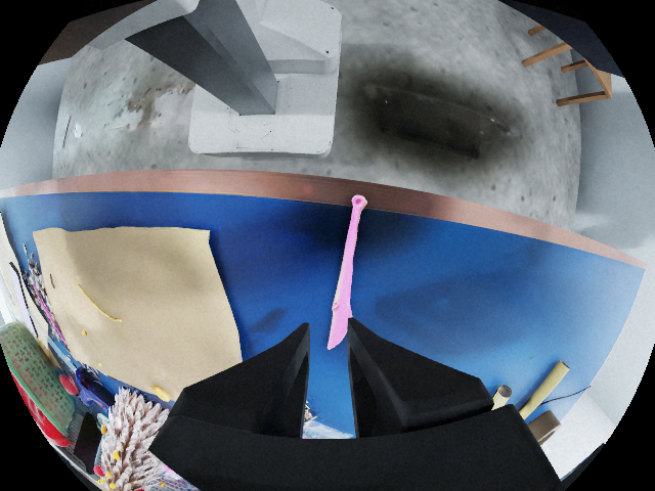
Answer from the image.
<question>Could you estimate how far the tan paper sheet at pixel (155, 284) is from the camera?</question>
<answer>0.143 m</answer>
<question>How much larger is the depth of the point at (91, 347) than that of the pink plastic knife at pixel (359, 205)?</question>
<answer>0.040 m</answer>
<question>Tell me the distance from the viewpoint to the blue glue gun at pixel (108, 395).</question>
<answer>0.189 m</answer>
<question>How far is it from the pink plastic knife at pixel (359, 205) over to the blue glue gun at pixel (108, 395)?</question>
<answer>0.429 m</answer>
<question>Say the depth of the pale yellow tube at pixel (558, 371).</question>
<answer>0.179 m</answer>
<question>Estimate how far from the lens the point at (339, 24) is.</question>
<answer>0.475 m</answer>
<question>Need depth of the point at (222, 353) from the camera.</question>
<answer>0.154 m</answer>
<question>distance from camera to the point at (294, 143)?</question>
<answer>0.679 m</answer>
